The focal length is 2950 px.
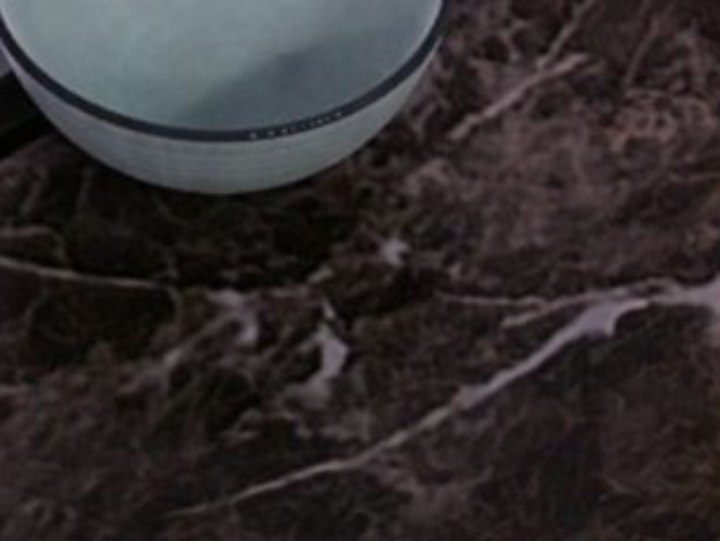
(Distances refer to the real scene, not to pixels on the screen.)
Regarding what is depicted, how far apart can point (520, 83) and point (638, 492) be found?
0.434 feet

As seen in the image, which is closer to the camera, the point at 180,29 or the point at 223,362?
the point at 223,362

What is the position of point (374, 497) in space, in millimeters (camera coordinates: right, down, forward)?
(3, 53, 685)

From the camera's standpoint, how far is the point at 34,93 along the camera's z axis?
27.41 inches

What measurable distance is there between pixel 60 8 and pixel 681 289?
0.559ft

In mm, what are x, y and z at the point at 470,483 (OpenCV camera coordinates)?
(26, 50, 689)

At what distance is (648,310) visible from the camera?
0.72 m

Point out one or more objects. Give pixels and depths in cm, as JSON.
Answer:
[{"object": "pale green bowl", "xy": [161, 46], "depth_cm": 75.7}]

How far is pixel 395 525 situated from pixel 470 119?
0.13 meters

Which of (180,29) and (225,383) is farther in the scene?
(180,29)

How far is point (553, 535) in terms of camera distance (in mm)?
680

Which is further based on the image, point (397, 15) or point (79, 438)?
point (397, 15)

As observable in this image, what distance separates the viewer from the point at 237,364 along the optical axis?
708 mm

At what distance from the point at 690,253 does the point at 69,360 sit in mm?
157

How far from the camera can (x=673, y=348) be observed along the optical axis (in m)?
0.72

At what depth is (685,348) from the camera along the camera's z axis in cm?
71.7

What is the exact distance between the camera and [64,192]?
74.1cm

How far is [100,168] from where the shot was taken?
2.450 ft
